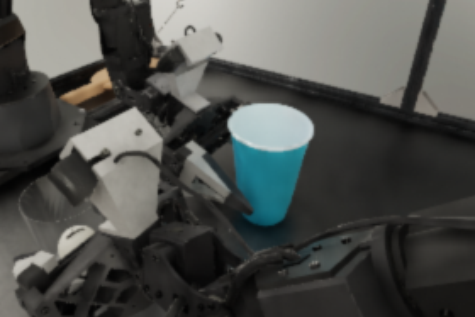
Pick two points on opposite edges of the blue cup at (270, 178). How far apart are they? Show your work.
Actual span: about 13.6 cm
Endpoints: (270, 103), (270, 225)
Apparent span = 225 - 103 = 122 px
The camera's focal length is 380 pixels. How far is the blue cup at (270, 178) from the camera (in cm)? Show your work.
Depth = focal length * actual span / apparent span = 380 * 13.6 / 122 = 42.4 cm
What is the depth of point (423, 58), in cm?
56.9
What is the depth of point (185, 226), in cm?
26.8
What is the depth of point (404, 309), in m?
0.144
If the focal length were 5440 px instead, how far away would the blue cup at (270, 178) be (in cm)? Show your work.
Depth = focal length * actual span / apparent span = 5440 * 13.6 / 122 = 606.4 cm
